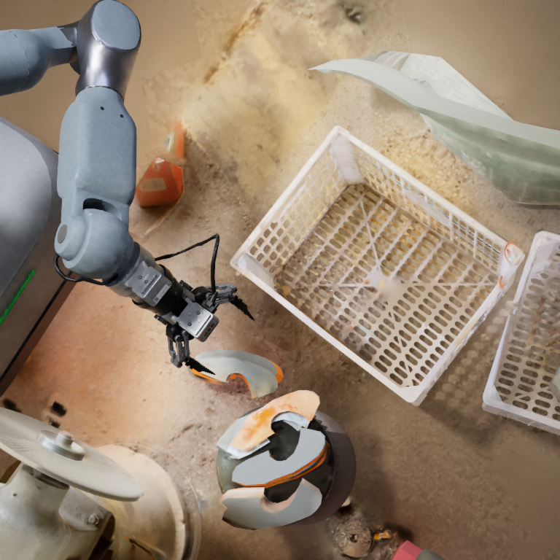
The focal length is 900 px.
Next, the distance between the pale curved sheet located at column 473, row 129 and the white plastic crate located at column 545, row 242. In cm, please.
21

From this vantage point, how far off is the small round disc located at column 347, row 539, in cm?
163

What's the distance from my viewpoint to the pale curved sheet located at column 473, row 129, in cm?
141

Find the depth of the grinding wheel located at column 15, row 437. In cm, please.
122

